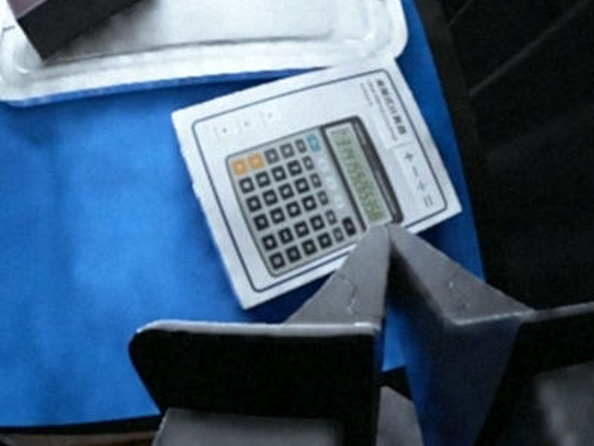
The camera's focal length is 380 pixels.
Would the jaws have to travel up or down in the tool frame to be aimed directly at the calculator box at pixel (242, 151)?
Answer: down
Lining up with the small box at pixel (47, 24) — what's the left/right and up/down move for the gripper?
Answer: left by 9.4 inches, up by 3.7 inches
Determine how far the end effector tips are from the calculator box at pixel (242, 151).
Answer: approximately 6.3 inches
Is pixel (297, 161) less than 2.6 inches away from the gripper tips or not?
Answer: nope
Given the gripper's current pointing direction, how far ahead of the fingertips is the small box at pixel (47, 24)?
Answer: approximately 5.9 inches
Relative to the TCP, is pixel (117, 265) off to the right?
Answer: nope
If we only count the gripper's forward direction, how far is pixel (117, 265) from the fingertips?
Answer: approximately 3.9 inches
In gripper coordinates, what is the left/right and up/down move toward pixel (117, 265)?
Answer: left by 6.8 inches, down by 3.3 inches
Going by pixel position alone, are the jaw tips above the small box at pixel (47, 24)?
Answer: nope
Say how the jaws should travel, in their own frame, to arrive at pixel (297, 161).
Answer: left by 1.7 inches, down by 0.9 inches, forward by 5.7 inches
